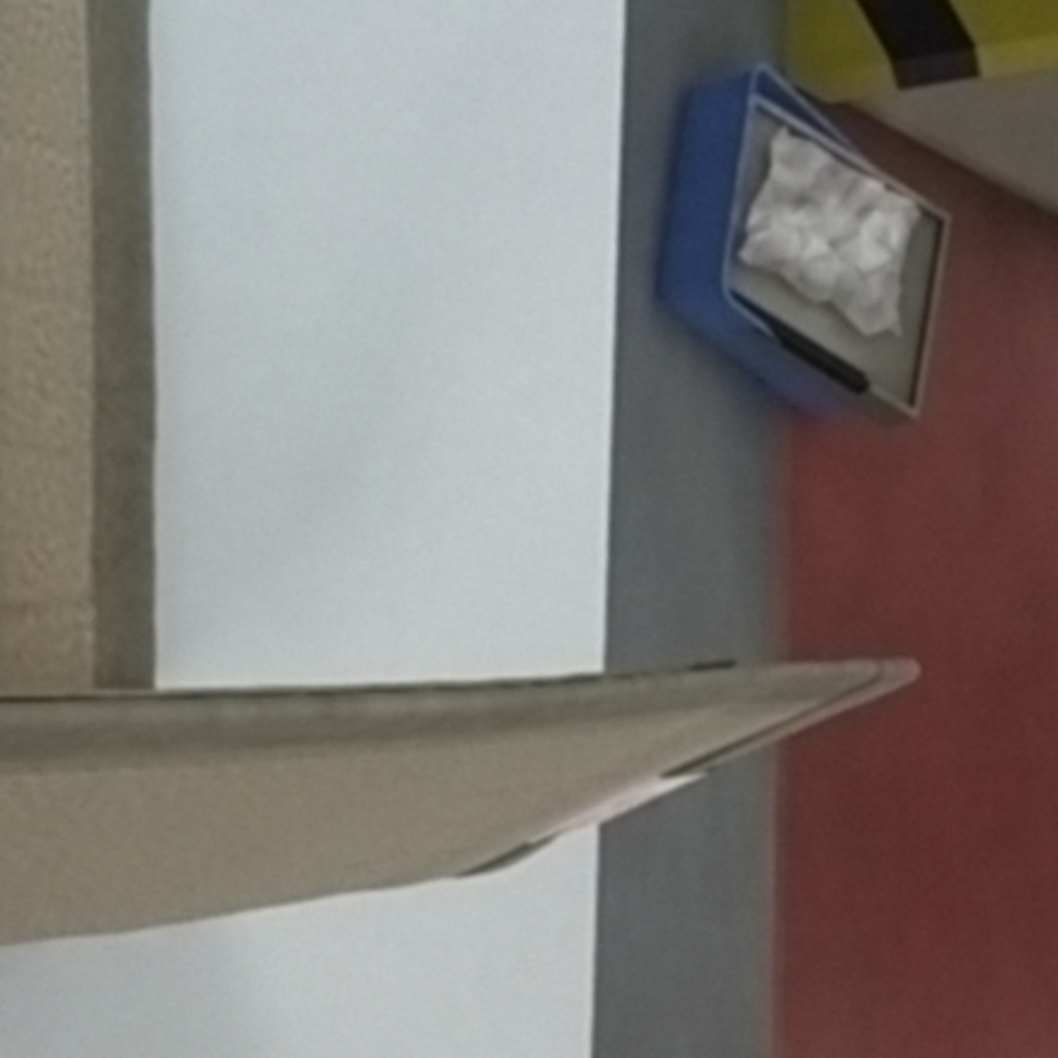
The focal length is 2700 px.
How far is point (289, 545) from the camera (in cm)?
53.9
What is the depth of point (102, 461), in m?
0.493
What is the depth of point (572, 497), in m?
0.621
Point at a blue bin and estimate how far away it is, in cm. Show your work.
Location: (727, 226)
Edge pixels: (780, 391), (824, 118)
Span in pixels = √((824 - 780)² + (391 - 118)²) = 277 px
Actual span ≈ 23.6 cm
Distance = focal length · actual span / span in pixels = 2700 · 23.6 / 277 = 230.0 cm
